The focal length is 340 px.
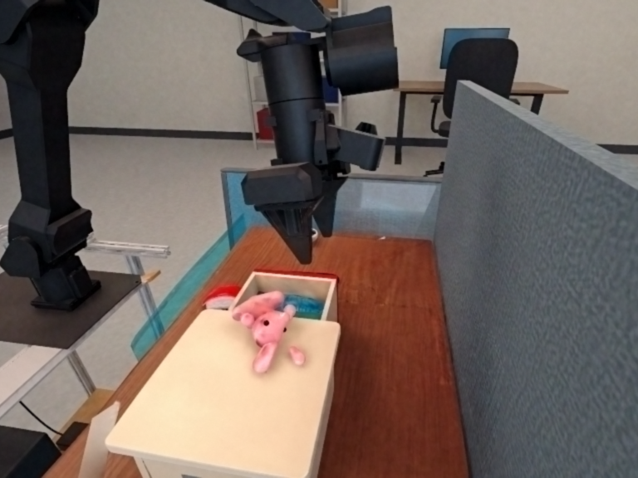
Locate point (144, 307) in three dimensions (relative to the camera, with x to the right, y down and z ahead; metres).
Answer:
(-0.401, 0.159, 0.827)

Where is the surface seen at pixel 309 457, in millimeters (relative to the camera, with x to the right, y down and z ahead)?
(-6, 152, 239)

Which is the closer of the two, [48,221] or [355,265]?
[48,221]

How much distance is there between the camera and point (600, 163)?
6.25 inches

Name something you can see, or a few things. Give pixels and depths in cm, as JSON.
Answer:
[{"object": "pink plush toy", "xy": [257, 314], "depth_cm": 33.3}]

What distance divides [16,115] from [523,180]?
1.670 feet

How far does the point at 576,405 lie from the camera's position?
0.158 meters

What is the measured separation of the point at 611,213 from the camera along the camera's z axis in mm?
143

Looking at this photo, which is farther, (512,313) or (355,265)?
(355,265)

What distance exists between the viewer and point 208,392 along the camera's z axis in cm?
28.8

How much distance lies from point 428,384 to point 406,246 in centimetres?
32.3

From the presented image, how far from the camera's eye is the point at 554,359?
182mm

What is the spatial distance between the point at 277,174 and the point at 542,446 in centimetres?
25.2

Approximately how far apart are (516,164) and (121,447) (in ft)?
1.185

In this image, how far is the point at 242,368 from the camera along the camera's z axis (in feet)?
1.007

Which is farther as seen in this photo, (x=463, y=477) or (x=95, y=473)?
(x=95, y=473)

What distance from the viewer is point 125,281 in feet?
1.939

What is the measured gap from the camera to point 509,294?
25.6cm
